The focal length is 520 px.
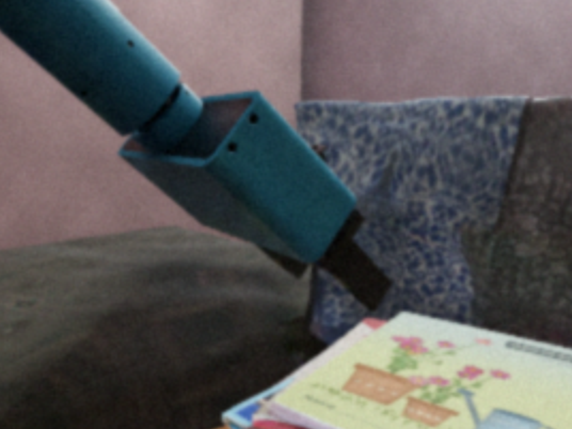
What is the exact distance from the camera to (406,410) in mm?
375

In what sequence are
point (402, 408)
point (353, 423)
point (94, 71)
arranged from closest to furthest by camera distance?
1. point (94, 71)
2. point (353, 423)
3. point (402, 408)

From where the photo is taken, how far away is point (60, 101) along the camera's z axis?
1.72 m

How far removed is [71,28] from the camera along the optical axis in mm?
228

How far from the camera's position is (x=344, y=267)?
31.8cm

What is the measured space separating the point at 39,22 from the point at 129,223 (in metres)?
1.76

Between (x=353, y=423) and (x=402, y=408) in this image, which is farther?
(x=402, y=408)

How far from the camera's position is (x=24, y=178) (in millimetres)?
1694

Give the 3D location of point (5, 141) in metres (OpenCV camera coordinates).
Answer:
(-0.971, -0.251, 1.646)

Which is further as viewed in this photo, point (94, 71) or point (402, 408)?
point (402, 408)

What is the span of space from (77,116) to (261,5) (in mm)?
858

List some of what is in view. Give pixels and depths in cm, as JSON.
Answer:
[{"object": "flower pot notebook", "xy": [515, 395], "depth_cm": 40.5}]

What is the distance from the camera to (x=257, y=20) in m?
2.06

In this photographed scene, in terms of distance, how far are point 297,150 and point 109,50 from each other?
10.3 cm

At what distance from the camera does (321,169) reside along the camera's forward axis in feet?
0.87

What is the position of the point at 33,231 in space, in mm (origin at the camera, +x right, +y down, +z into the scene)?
(-915, 57, 1733)

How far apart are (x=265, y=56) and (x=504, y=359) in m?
1.83

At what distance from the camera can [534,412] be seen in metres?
0.38
